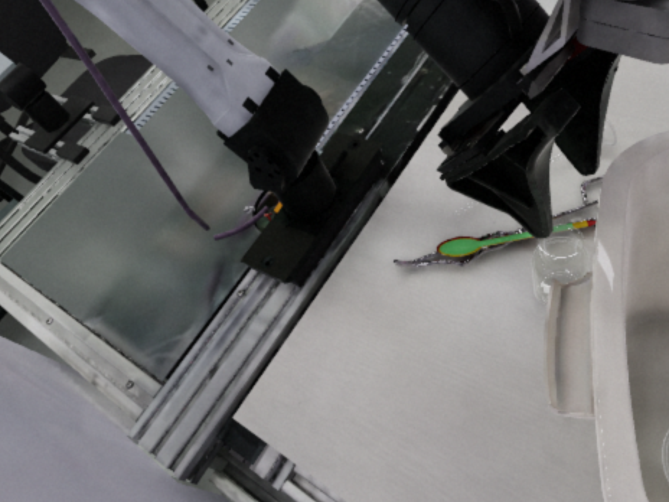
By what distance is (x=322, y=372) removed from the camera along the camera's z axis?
46.6 cm

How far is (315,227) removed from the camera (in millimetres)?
537

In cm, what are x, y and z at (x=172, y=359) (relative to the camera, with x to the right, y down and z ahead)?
(-17.6, 12.1, 53.8)

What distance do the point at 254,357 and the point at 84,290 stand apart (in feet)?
0.969

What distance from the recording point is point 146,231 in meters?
0.684

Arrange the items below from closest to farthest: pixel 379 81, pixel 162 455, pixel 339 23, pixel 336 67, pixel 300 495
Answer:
1. pixel 300 495
2. pixel 162 455
3. pixel 379 81
4. pixel 336 67
5. pixel 339 23

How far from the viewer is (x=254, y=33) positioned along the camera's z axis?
887 mm

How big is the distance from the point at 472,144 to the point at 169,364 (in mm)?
409

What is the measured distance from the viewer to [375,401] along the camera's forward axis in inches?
16.87

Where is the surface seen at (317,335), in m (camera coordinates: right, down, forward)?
(-0.016, 0.087, 0.492)

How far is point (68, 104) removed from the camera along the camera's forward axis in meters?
0.987

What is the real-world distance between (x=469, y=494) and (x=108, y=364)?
44.4 cm

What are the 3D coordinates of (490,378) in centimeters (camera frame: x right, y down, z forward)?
(13.5, 11.0, 40.1)

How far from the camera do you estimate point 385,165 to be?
0.590 metres

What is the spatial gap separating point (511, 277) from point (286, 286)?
0.240m

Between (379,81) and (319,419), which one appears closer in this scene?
(319,419)

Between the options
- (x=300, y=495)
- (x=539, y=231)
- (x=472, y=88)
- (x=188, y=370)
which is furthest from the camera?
(x=188, y=370)

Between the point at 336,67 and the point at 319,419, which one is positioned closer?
the point at 319,419

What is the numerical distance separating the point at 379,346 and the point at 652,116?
367 millimetres

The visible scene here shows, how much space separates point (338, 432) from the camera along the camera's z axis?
0.426m

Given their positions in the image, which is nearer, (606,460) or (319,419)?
(606,460)

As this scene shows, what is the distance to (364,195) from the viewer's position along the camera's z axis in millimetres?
579

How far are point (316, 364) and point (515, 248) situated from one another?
0.225 meters
